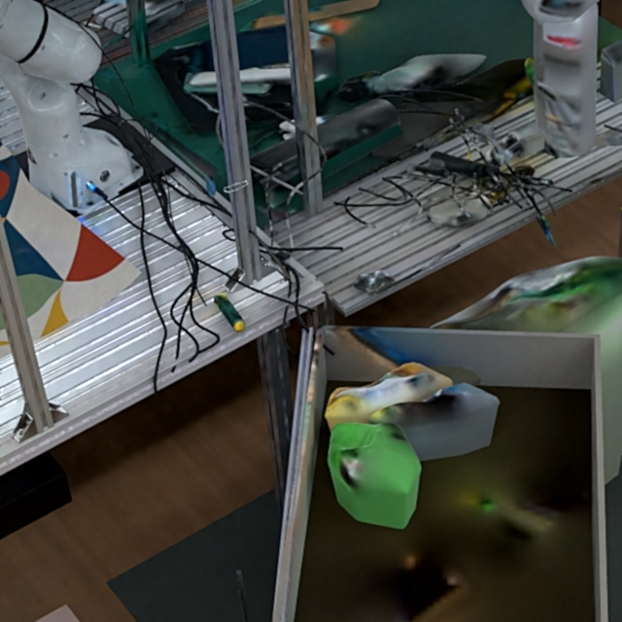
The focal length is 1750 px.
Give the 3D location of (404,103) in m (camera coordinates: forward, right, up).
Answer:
(3.564, 0.192, 0.424)

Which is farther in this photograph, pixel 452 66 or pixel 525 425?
pixel 452 66

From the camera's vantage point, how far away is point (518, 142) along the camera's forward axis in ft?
11.112

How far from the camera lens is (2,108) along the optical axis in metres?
3.591

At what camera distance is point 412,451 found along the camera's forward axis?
9.462 feet

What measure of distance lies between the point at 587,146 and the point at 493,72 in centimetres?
30.6

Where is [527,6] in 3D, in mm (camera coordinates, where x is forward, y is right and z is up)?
(3236, 401, 565)

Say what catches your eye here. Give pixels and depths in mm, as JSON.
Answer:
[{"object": "toy", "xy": [229, 314], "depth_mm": 3043}]

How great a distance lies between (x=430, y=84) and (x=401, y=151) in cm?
22.5

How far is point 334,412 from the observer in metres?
2.977

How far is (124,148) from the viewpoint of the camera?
3.436 meters

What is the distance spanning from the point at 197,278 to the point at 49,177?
14.43 inches

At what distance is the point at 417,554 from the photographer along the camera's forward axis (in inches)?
113.37

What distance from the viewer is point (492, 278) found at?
4.214 m

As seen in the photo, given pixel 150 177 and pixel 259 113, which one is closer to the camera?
pixel 150 177

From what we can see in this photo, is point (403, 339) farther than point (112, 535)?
No

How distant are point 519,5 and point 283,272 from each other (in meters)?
1.026

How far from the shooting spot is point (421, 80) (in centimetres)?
358.3
